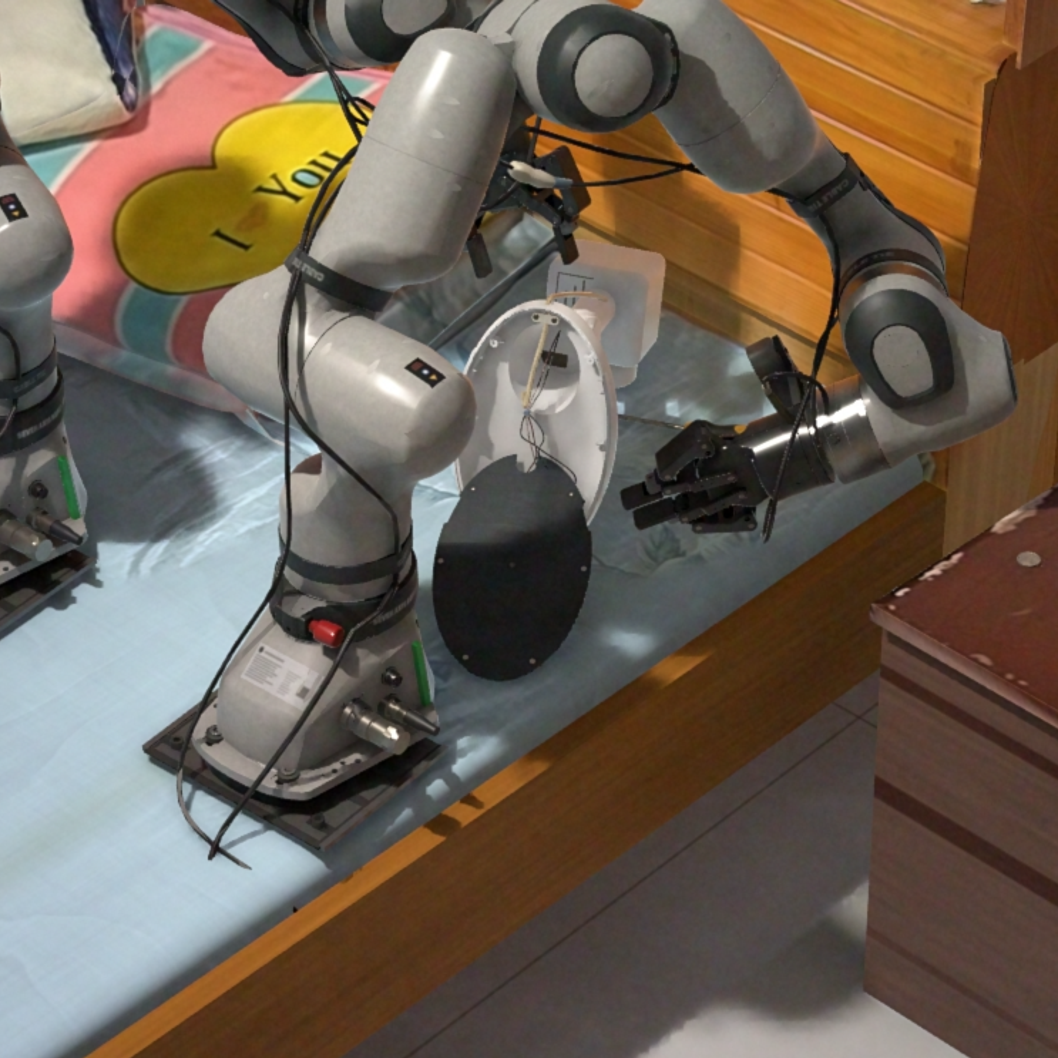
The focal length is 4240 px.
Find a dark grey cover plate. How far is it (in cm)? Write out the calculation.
Pixel: (516, 587)
Edges: (434, 554), (589, 580)
Span in pixels = √((589 - 434)² + (580 - 554)²) = 157 px
Real span ≈ 14.4 cm
Depth = focal length × real span / span in pixels = 4240 × 14.4 / 157 = 388.9 cm
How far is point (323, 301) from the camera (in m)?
3.458
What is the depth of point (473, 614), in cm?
379.1
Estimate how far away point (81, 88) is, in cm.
415.4
